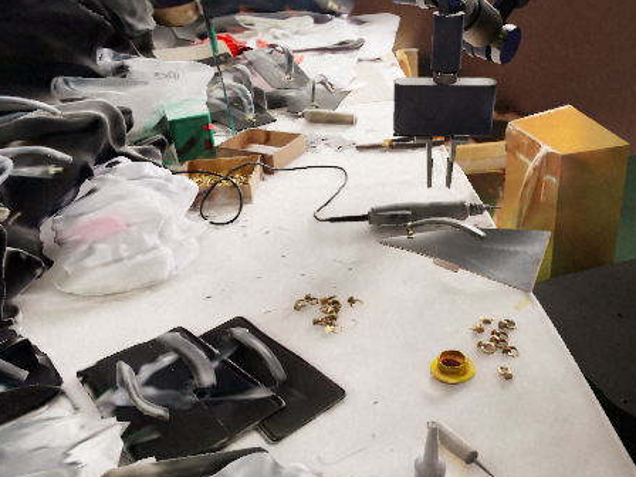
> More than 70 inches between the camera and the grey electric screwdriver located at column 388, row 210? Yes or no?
no
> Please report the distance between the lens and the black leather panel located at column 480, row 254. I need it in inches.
40.2 inches
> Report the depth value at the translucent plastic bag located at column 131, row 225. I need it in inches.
43.6 inches
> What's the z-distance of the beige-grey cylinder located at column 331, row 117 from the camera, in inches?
65.9 inches
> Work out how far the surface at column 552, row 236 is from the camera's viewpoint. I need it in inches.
75.3 inches
